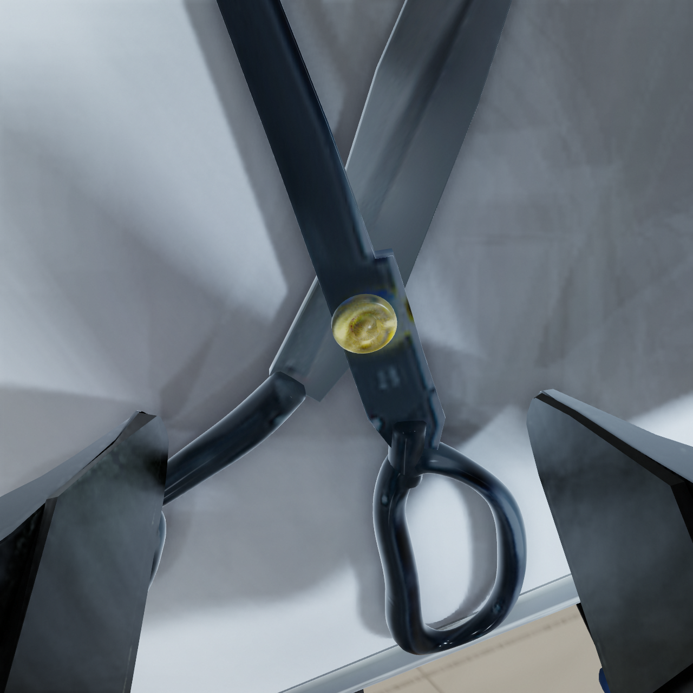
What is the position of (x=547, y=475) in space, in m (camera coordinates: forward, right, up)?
(0.139, 0.044, -0.028)

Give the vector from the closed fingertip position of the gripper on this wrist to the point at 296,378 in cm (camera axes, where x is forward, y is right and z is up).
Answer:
(0.1, -1.1, 0.4)

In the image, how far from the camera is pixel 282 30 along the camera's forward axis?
0.101 metres

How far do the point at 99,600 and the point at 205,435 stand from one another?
4.8 cm

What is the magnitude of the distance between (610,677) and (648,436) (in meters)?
0.046

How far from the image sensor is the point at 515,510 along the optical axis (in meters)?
0.168

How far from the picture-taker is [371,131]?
11.4 cm

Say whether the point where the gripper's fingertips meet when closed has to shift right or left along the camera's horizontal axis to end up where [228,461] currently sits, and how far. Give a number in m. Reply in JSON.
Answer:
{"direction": "left", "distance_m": 0.027}

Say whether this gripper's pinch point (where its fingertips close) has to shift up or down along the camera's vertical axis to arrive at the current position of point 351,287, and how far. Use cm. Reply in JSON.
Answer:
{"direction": "up", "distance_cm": 2.3}

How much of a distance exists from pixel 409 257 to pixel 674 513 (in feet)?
0.220

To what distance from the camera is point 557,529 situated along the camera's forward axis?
0.444 feet

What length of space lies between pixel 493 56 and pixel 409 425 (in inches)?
3.11

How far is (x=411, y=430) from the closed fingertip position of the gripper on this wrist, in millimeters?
18

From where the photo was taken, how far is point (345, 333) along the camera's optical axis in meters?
0.130

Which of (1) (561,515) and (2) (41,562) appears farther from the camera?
(1) (561,515)

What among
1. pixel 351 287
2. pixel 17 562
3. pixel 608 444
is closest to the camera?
pixel 17 562

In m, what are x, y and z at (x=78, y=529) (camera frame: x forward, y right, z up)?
(0.097, -0.041, -0.028)

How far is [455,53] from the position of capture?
10.9 cm

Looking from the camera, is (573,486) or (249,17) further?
(573,486)

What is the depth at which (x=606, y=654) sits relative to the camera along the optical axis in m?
0.116

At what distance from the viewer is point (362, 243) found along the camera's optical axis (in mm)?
123

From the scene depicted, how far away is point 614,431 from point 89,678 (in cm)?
9.6

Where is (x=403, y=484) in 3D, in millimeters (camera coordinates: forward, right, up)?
(155, 14, -34)

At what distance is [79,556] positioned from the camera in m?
0.097

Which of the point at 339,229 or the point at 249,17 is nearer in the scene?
the point at 249,17

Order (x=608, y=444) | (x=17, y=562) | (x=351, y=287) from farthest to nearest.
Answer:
(x=351, y=287), (x=608, y=444), (x=17, y=562)

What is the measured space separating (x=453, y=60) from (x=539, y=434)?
81 millimetres
